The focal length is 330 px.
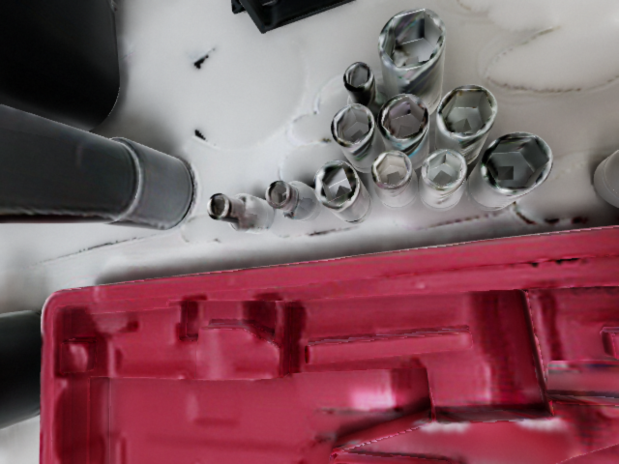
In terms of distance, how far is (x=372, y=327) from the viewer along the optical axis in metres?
0.090

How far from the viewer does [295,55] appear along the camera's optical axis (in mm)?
115

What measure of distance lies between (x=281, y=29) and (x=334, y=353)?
4.30 inches

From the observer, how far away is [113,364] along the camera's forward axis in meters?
0.111

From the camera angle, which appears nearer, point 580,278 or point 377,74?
point 580,278

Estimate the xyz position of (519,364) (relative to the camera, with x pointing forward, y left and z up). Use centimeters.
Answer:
(7.8, -4.9, -3.1)

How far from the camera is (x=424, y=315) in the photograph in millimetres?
86

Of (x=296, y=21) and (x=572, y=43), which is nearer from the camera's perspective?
(x=572, y=43)

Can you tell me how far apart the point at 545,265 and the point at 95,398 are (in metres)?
0.141

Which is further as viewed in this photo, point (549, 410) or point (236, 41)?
point (236, 41)

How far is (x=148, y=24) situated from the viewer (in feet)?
0.456

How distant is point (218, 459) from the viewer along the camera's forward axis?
0.344 feet

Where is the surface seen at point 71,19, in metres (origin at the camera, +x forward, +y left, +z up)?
(0.116, 0.083, 0.074)

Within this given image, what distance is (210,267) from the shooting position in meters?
0.118

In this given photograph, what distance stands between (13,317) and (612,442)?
0.191 meters

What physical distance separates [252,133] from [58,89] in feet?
0.221

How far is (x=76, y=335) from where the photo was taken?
0.384 ft
